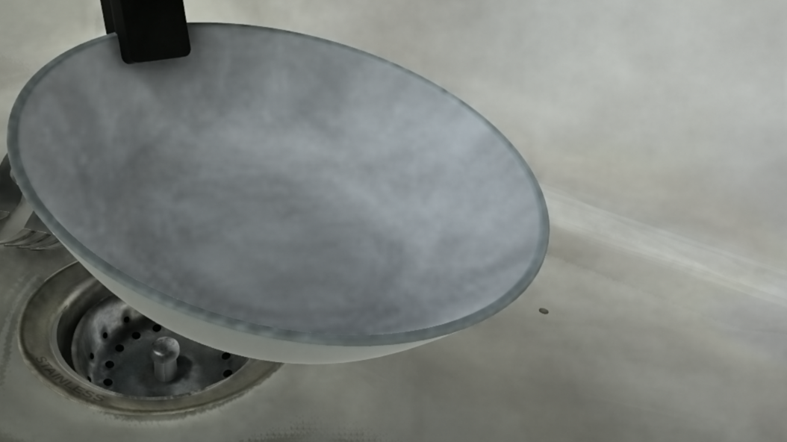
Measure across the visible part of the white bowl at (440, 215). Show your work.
Actual size ≈ 13.0 cm
Edges: (7, 128), (543, 262)
Size in pixels = √((543 − 7)² + (262 − 128)²) = 552 px
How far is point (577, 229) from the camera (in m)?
0.394
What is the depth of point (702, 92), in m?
0.360
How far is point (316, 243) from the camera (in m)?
0.225
